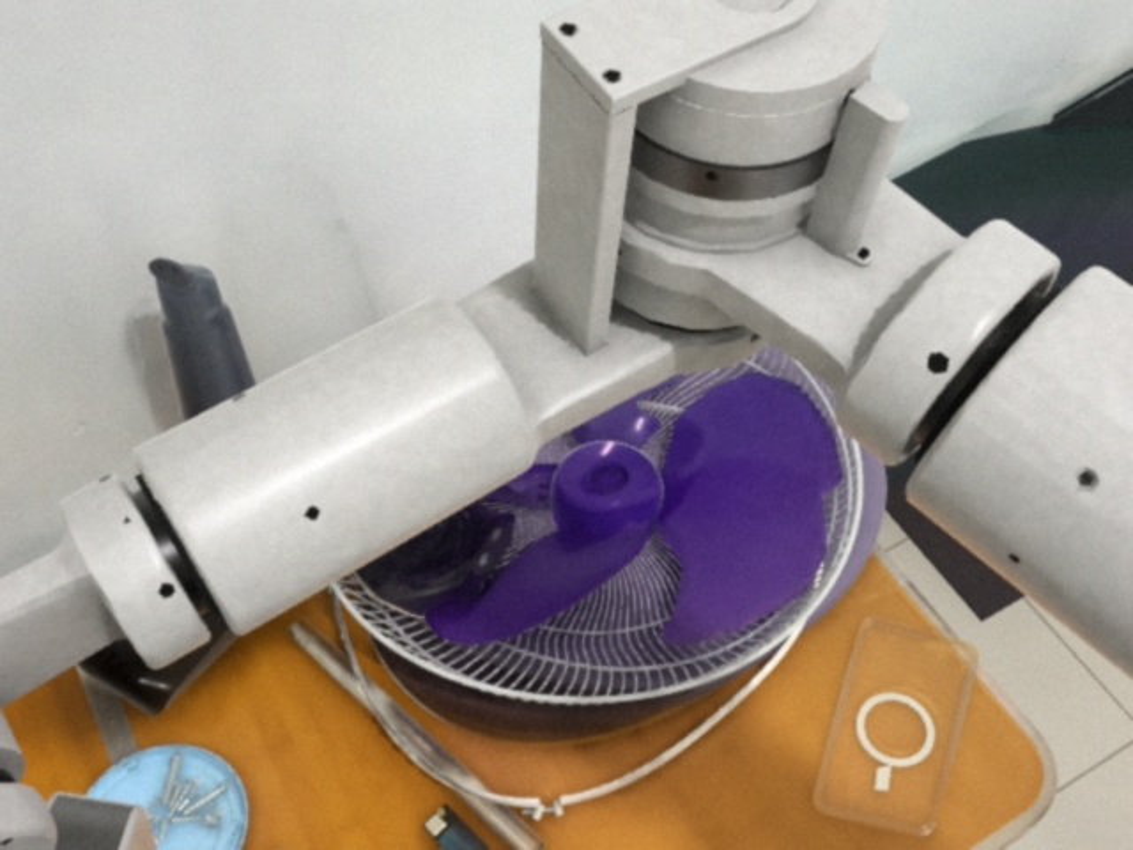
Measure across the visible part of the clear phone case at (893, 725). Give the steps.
Real size ≈ 9.1 cm
Edges: (835, 711), (957, 742)
Apparent size = √((957 − 835)² + (742 − 711)²) = 126 px
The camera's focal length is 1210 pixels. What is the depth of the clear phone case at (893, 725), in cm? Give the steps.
Depth = focal length × real size / apparent size = 1210 × 9.1 / 126 = 87.4 cm
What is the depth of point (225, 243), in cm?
90.8
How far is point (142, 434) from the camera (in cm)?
100.9
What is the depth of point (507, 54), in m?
0.92
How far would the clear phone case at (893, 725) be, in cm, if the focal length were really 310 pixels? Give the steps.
Depth = focal length × real size / apparent size = 310 × 9.1 / 126 = 22.4 cm
